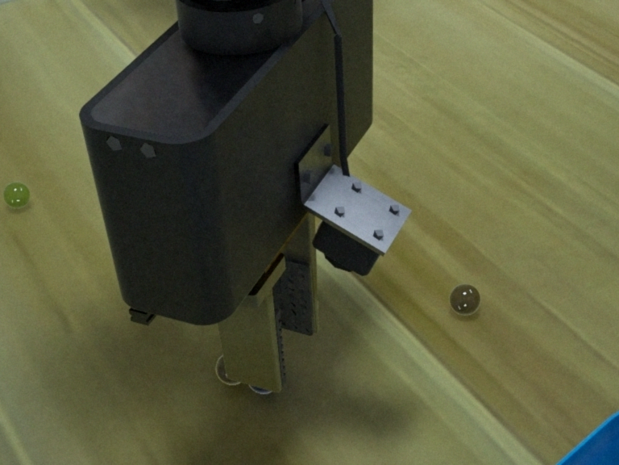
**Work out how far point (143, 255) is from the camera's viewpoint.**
14.7 inches.

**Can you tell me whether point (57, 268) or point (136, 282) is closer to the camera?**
Point (136, 282).

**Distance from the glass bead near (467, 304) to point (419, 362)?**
1.4 inches.

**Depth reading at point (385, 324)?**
21.2 inches.

